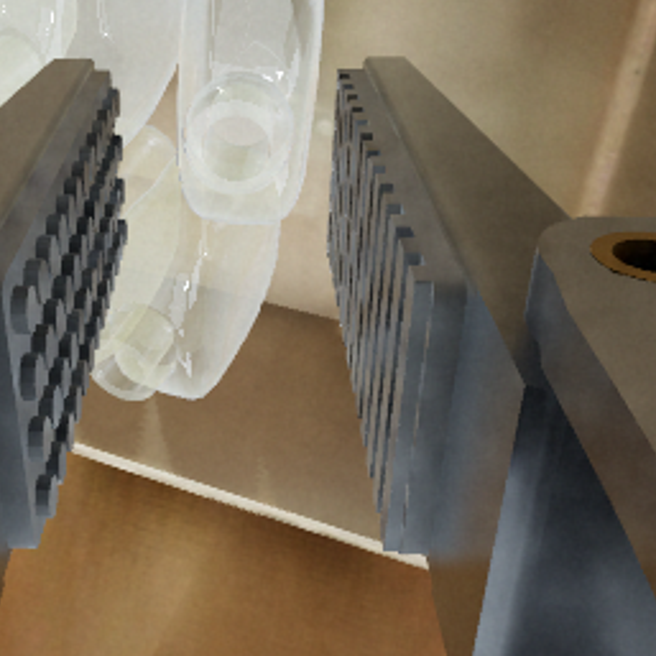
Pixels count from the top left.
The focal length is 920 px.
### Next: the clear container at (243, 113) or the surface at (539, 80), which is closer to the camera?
The clear container at (243, 113).

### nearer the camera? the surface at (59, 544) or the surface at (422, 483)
The surface at (422, 483).

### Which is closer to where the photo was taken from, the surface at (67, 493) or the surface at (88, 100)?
The surface at (88, 100).

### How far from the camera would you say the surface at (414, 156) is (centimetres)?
7.4 centimetres.

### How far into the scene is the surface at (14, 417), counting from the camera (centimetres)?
5.8 centimetres.

